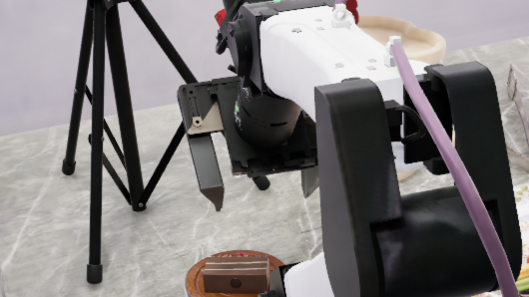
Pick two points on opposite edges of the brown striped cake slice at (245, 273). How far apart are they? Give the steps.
Actual span ≈ 6.8 cm
Endpoints: (202, 273), (269, 273)
Span in the image = 269 − 202 = 67 px
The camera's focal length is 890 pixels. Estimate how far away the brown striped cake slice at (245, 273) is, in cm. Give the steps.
Distance = focal length × actual span / span in the image = 890 × 6.8 / 67 = 90.3 cm
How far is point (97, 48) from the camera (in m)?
0.958
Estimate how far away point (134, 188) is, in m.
1.101
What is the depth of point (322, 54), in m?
0.532
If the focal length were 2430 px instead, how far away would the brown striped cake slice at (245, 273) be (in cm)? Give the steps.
Distance = focal length × actual span / span in the image = 2430 × 6.8 / 67 = 246.6 cm
